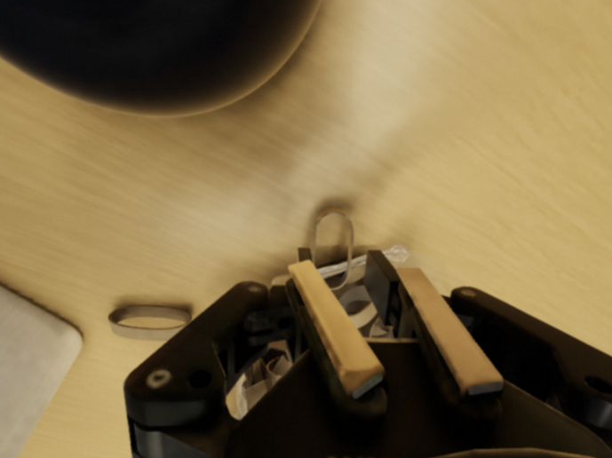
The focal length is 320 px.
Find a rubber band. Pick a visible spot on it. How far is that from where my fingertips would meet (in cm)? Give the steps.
Where the fingertips would meet: pixel (338, 265), depth: about 17.3 cm
Rubber band: pixel (143, 332), depth: about 22.7 cm
Forward = object depth - fingertip depth = 22.7 - 17.3 = 5.4 cm
Right of the fingertips: about -13.1 cm
Down from the fingertips: about 5.7 cm
Total distance = sqrt(forward^2 + right^2 + down^2) = sqrt(5.4^2 + (-13.1)^2 + 5.7^2) = 15.3 cm
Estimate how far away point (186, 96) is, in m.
0.125
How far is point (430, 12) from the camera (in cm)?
15.3
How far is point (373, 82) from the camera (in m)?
0.169
